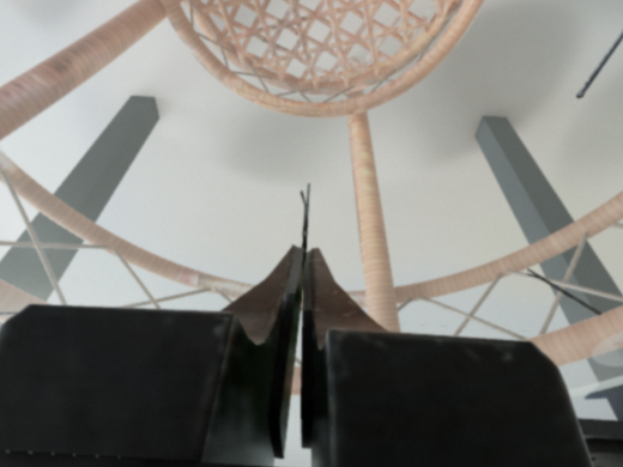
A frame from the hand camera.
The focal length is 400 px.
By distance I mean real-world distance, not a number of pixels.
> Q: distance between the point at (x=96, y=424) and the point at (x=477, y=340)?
3.2 cm
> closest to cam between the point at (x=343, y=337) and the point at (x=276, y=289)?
The point at (x=343, y=337)
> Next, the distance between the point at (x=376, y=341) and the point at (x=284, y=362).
5.6 cm
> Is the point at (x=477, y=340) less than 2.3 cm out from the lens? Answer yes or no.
No
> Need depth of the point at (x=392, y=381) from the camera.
3.3 cm
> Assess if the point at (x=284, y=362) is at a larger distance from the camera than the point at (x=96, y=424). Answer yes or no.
Yes
